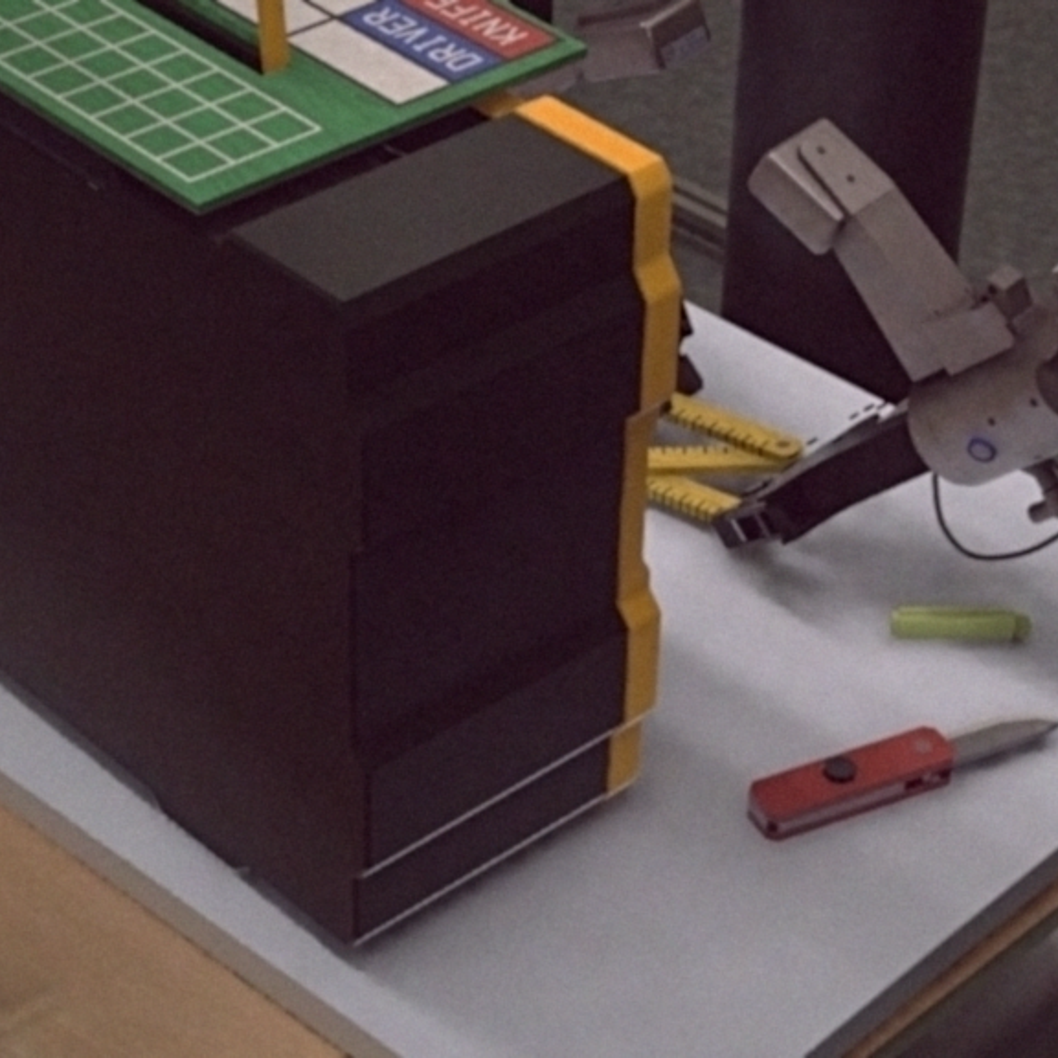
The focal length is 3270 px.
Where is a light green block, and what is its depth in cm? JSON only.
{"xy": [952, 629], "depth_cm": 149.3}
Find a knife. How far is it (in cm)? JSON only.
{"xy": [810, 783], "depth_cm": 138.5}
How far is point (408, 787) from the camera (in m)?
1.257
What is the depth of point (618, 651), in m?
1.317
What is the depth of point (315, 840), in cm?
128.4
